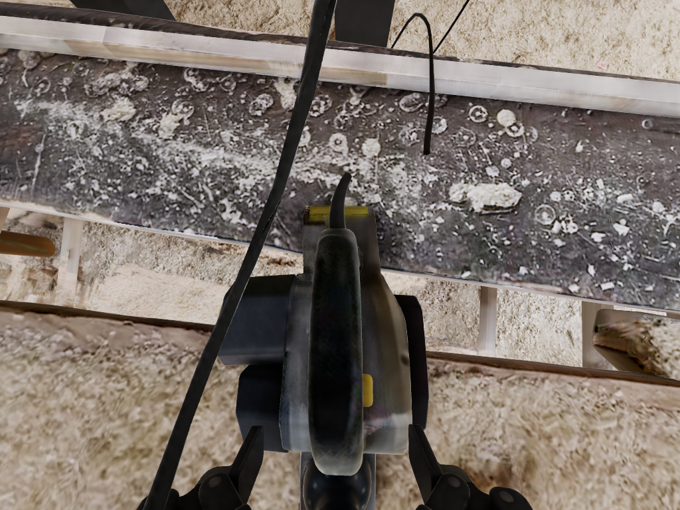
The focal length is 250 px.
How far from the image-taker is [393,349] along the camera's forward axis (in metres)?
0.20

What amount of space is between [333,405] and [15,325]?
410 mm

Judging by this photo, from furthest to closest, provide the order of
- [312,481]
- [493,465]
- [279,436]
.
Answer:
[493,465] > [312,481] > [279,436]

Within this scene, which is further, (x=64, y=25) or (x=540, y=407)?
(x=64, y=25)

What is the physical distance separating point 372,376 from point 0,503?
405mm

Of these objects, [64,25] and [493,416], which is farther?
[64,25]

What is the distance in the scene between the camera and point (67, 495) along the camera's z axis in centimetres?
25.0

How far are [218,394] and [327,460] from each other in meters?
0.19

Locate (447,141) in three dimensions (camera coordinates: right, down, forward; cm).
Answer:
(13.1, -14.0, 30.9)

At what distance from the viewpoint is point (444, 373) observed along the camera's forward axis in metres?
0.28

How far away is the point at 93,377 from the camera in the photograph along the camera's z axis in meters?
0.28

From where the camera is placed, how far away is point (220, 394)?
270mm

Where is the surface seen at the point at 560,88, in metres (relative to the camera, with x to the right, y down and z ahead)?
(0.255, -0.192, 0.291)

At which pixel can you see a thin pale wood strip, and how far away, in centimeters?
[218,58], 30.6 centimeters

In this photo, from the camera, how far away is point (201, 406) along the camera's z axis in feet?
0.88

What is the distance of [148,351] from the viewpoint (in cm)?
28.6

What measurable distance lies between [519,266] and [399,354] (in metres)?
0.19

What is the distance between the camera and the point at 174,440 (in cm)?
8.2
